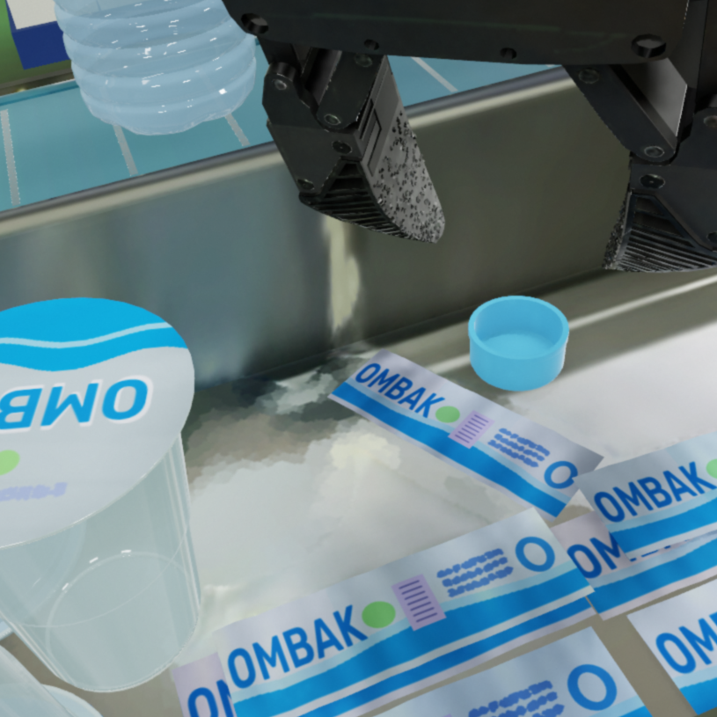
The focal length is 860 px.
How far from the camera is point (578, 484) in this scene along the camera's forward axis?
0.853ft

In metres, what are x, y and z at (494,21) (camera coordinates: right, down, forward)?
(0.022, -0.054, 0.138)

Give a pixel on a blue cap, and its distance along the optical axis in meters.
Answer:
(511, 339), 0.311 meters

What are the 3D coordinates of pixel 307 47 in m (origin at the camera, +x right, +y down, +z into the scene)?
(-0.011, -0.069, 0.188)

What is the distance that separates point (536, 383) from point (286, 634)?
119 millimetres

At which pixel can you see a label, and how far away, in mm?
(634, 508), 252 mm

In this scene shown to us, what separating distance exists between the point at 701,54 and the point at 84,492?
141 mm

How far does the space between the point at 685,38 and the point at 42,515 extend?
147mm

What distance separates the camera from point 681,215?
0.20 meters

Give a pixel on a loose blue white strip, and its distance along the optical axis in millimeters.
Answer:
[519,457], 270 millimeters

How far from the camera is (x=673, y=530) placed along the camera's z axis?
0.806 ft

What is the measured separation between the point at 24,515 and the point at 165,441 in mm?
30

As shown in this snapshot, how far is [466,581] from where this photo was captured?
239 millimetres

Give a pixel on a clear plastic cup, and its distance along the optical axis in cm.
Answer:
(53, 544), 16.7 cm

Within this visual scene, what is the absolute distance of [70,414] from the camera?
179 mm

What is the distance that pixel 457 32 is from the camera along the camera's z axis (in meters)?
0.14

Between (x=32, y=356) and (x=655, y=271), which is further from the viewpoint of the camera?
(x=655, y=271)

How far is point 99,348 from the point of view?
0.20m

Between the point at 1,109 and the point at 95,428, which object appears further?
the point at 1,109

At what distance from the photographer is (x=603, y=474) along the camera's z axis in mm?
262

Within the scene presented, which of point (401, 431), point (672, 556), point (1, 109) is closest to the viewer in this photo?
point (672, 556)
